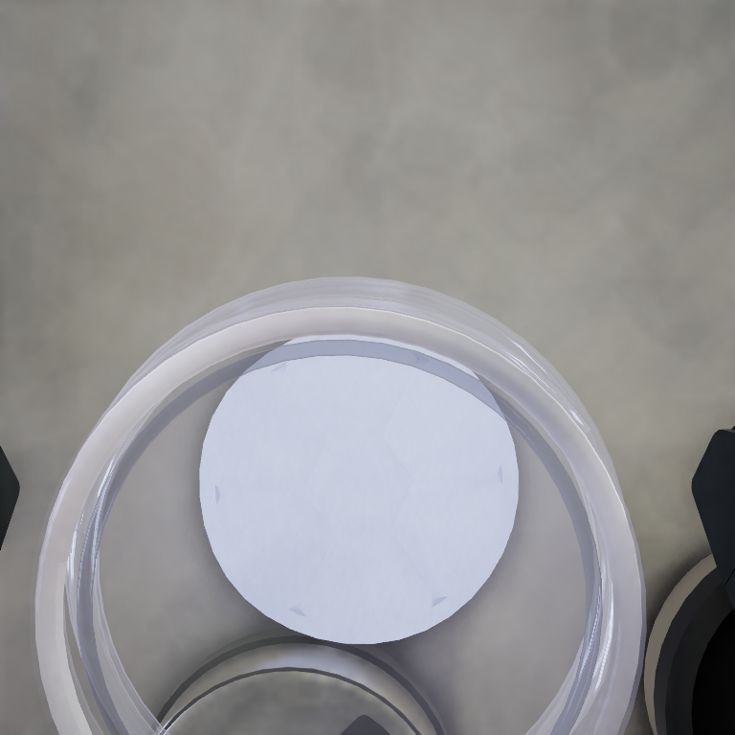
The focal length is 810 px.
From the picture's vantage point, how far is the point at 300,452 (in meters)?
0.128

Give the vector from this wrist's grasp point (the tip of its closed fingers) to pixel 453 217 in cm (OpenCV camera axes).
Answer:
(1.7, -3.3, 5.1)

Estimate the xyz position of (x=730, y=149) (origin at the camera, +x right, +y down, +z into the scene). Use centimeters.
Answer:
(6.6, -4.0, 14.7)

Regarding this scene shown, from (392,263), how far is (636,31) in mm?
62

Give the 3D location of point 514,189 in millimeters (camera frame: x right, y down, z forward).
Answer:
(27, -32, 147)

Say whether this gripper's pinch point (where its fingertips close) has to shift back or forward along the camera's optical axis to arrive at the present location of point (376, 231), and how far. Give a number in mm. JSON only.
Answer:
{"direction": "forward", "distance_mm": 52}

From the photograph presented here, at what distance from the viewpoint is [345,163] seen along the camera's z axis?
0.484 feet

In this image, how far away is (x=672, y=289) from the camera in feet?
0.480

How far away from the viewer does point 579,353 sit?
0.146 metres

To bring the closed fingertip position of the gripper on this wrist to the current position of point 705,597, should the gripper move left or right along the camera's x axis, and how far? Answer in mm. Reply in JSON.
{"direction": "right", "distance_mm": 55}

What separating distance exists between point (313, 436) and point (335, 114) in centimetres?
6.1

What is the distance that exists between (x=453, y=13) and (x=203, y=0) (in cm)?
4.6

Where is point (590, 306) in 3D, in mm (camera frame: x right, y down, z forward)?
(40, -11, 147)

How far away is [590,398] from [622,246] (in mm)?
28

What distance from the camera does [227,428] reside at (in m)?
0.128

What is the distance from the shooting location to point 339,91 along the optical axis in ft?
0.485

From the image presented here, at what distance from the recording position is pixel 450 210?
147 mm

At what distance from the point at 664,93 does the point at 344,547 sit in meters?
0.099

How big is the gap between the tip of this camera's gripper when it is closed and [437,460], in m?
0.037

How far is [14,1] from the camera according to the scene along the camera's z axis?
0.149 metres

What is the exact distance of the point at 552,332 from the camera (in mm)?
147
